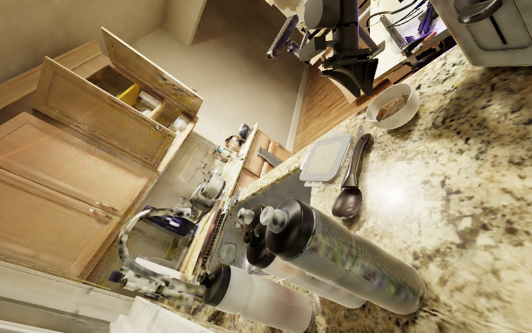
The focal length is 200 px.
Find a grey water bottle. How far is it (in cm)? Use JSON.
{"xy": [395, 282], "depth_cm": 24.8}
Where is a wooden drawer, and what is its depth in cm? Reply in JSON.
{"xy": [251, 161], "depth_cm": 169.0}
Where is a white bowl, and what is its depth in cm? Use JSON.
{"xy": [391, 123], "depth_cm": 44.1}
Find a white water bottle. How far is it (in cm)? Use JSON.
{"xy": [236, 288], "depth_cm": 33.5}
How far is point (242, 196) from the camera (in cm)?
112.7
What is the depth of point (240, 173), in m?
1.539
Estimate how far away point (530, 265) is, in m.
0.220
